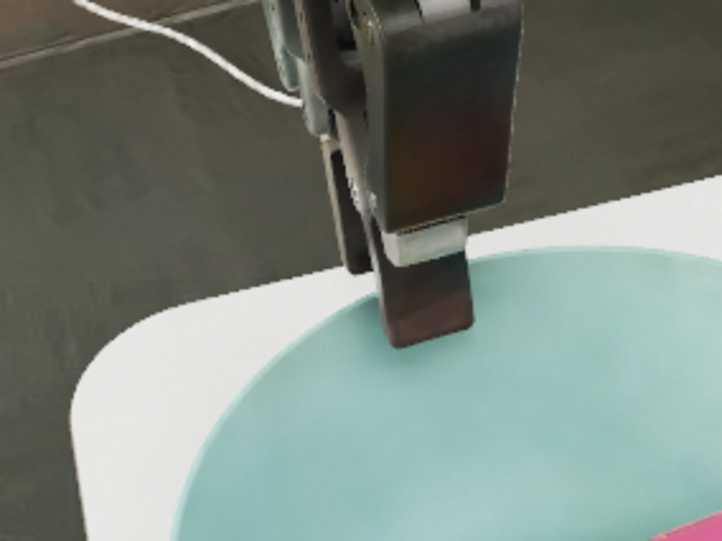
The scene depth at the point at (380, 181) is 287 millimetres.
In this image, the depth of the point at (702, 394) is roughly 358 millimetres.
Of the point at (621, 44) and the point at (321, 486), the one with the larger depth is the point at (621, 44).
Comparing how far the point at (186, 410) and the point at (263, 232) are from the camera, the nearer is the point at (186, 410).
From the lens, the point at (36, 11) is about 1773 millimetres away.
The direct distance between the point at (186, 410) and the point at (263, 232) works out to 1064 millimetres.
